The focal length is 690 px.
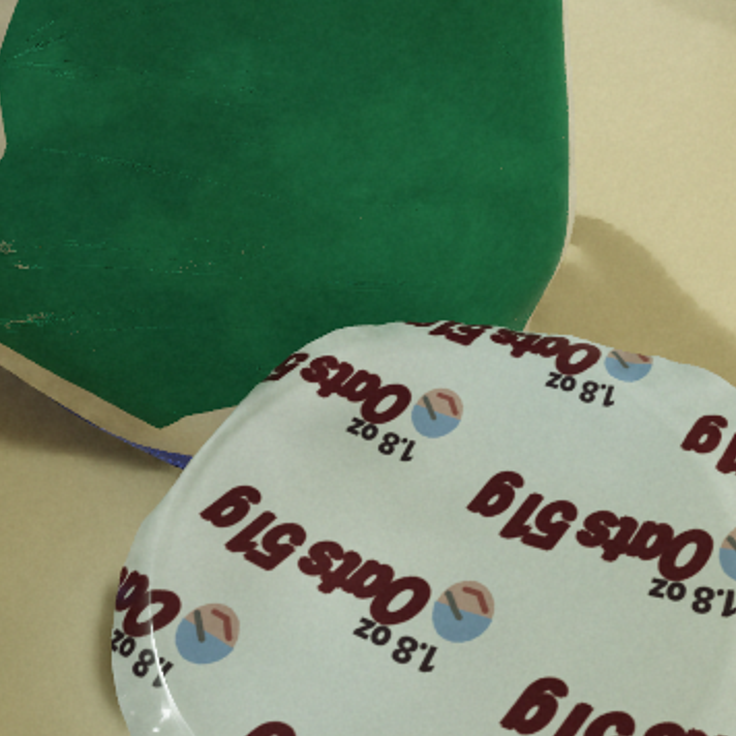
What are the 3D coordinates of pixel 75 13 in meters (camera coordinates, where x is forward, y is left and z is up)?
(0.098, 0.051, 0.058)

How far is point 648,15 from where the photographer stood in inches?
19.89

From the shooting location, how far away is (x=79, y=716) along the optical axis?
0.158 m

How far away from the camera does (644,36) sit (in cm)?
46.3

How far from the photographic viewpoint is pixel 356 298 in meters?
0.149

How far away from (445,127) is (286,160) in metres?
0.032

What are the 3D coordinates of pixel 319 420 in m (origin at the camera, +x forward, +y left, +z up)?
(0.112, 0.008, -0.009)

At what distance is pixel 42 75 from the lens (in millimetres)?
104

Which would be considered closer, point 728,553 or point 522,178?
point 728,553

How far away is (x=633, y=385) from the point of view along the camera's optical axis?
0.346 feet

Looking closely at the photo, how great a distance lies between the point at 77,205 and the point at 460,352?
0.255ft

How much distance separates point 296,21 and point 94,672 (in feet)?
0.541

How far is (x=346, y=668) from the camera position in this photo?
8.3 cm

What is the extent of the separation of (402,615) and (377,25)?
0.315ft

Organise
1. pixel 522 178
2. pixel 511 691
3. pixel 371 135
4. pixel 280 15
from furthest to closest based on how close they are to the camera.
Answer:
pixel 522 178 > pixel 371 135 > pixel 280 15 > pixel 511 691

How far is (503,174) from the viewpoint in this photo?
0.144 metres

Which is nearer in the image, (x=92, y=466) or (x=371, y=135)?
(x=371, y=135)
